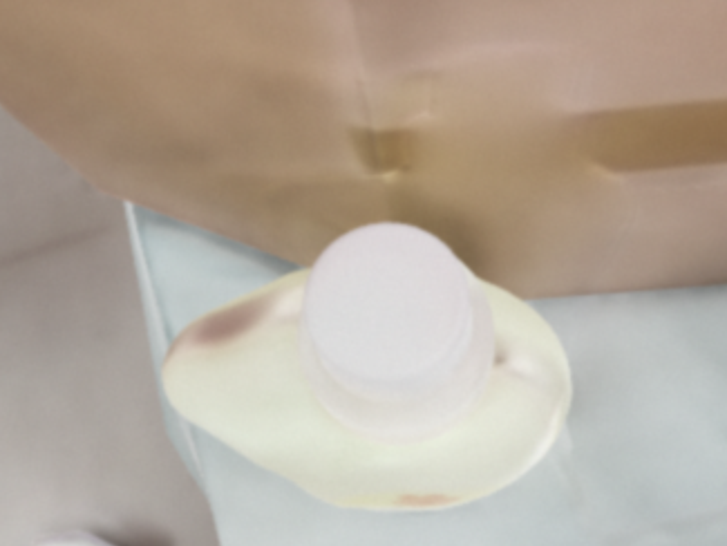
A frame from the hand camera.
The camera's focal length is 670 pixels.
### depth from camera for the surface at column 663, row 359
Answer in millimetres.
419 millimetres

### At what distance from the camera does the surface at column 484, row 453 appear? Answer in millimetres.
226 millimetres

### I'm trying to figure out if the surface at column 139, row 464 or the surface at column 685, row 79 is closer to the camera. Which?
The surface at column 685, row 79

### what is distance of the surface at column 582, row 164 to the camera
Answer in millimetres.
253 millimetres

### Tell me how far into the scene the surface at column 678, row 356 sits, measured from the camera. Answer in millimetres.
418 millimetres

### How far is the surface at column 276, row 392 from me, looking through this camera? Answer in millimetres.
230 millimetres

### How far is it from the surface at column 139, row 464 over to the surface at column 663, row 359? Answer in millimetres.
750 millimetres

